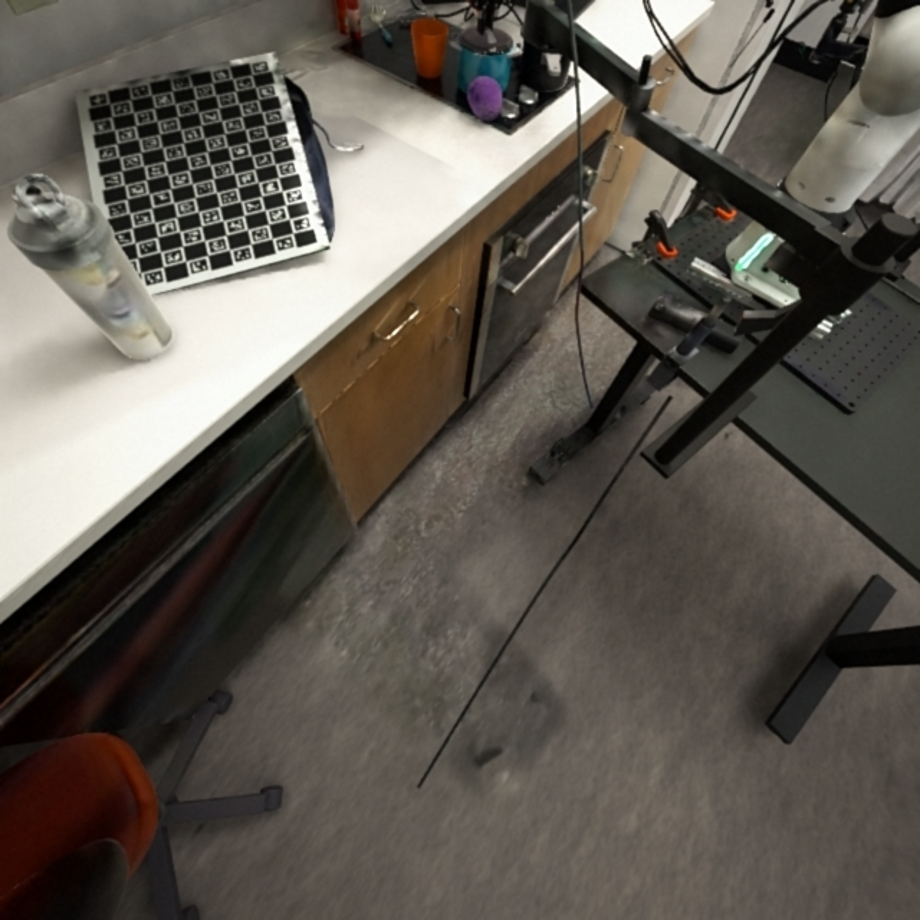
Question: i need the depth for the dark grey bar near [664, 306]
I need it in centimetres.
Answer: 81.8 cm.

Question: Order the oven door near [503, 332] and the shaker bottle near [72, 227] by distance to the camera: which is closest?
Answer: The shaker bottle.

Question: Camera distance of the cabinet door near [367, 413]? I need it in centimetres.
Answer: 99.1 cm.

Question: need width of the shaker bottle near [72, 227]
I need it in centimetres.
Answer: 8.5 cm.

